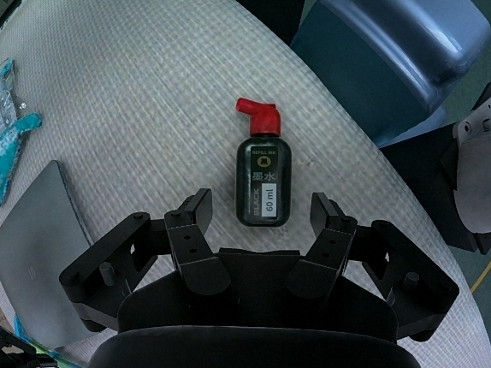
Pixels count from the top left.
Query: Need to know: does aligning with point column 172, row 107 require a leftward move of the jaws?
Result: Yes.
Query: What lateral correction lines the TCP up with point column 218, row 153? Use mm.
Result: 42 mm left.
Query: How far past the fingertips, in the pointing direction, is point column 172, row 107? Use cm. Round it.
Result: That'd be 9 cm.
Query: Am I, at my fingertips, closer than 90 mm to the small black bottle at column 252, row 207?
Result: Yes.
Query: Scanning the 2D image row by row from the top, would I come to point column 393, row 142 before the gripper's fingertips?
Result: Yes.
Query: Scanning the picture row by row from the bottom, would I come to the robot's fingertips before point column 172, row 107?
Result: Yes.
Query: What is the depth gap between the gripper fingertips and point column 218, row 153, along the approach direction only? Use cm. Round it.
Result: Approximately 8 cm.
